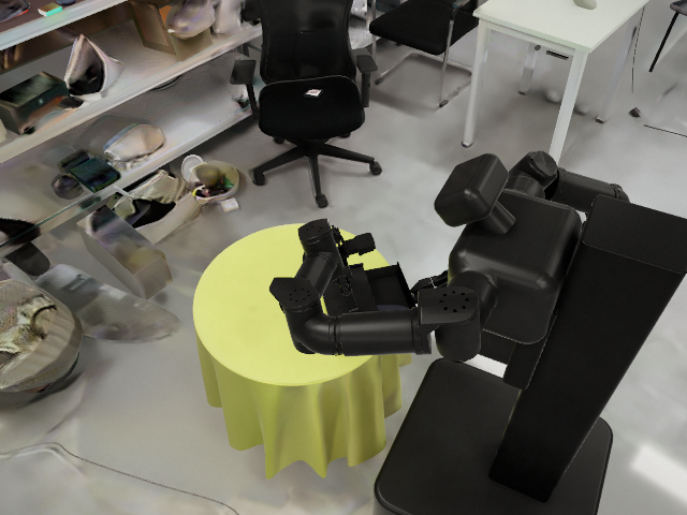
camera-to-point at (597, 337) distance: 1.2 m.
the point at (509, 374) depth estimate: 1.4 m.
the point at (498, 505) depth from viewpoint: 1.8 m.
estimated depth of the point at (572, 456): 1.6 m.
